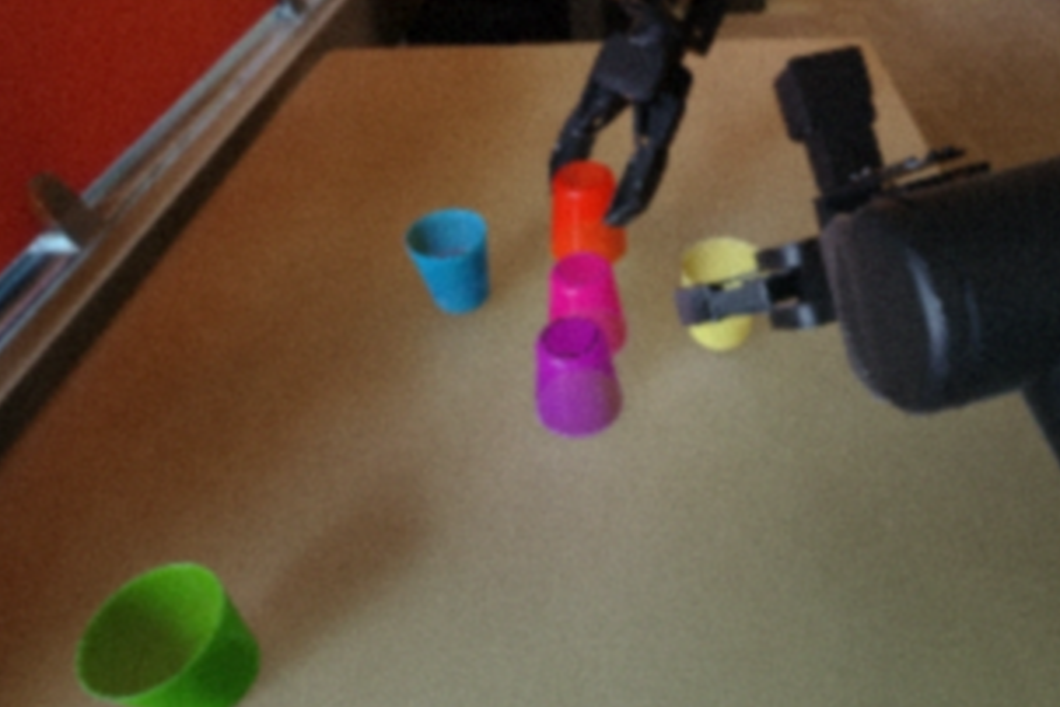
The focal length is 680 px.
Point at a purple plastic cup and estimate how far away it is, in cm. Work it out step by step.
Pixel: (568, 355)
Endpoints: (578, 315), (578, 437)
Size in pixels = 437 − 315 = 122 px
Physical size ≈ 10.5 cm
Distance from the camera = focal length × physical size ÷ size in pixels = 680 × 10.5 ÷ 122 = 58.5 cm
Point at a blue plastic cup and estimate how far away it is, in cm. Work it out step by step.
Pixel: (463, 278)
Endpoints: (447, 210), (447, 311)
Size in pixels = 311 − 210 = 101 px
Physical size ≈ 10.3 cm
Distance from the camera = focal length × physical size ÷ size in pixels = 680 × 10.3 ÷ 101 = 69.3 cm
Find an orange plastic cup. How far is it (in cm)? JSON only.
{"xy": [592, 194], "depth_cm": 61.9}
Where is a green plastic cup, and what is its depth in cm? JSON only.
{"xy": [148, 645], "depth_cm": 43.5}
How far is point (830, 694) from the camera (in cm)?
43.6
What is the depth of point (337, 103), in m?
1.036
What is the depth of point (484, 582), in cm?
49.6
